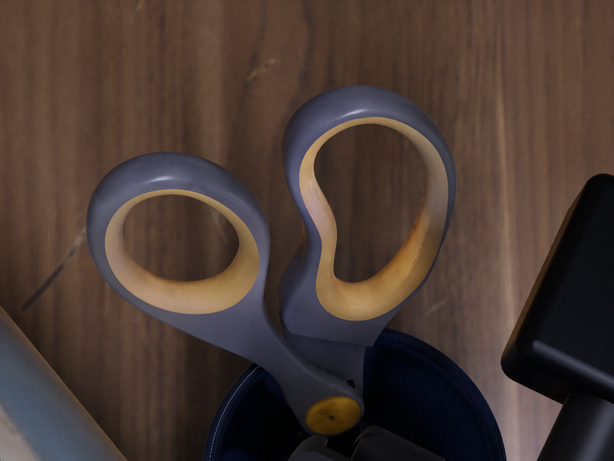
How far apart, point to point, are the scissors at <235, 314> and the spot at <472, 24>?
21.2 centimetres
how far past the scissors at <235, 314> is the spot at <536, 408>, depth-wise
13.4 centimetres
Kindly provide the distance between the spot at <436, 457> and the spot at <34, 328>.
21.5 centimetres
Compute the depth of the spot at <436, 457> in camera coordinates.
29.7 centimetres
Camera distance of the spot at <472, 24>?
49.7 centimetres
